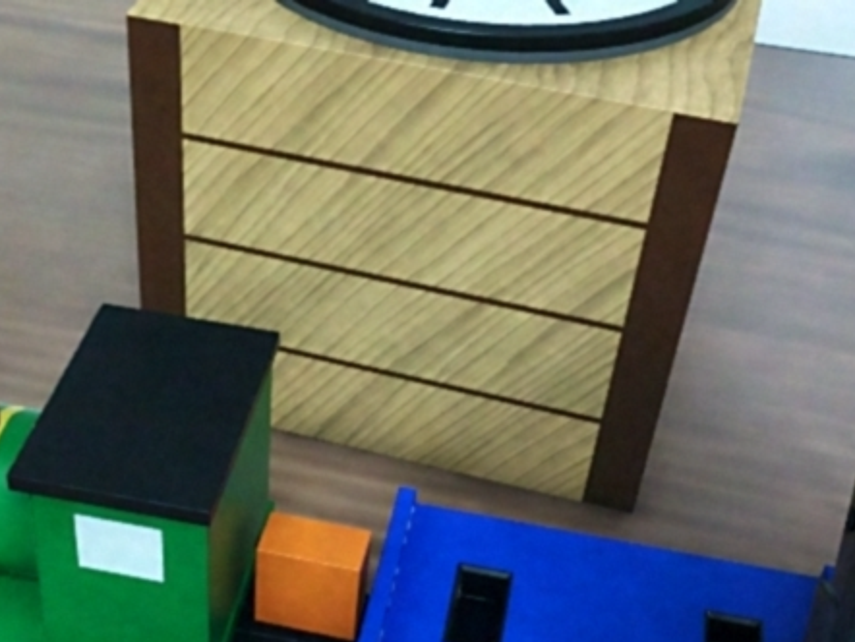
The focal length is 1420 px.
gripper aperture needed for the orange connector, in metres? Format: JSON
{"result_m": 0.023}

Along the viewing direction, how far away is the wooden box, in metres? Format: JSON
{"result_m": 0.353}

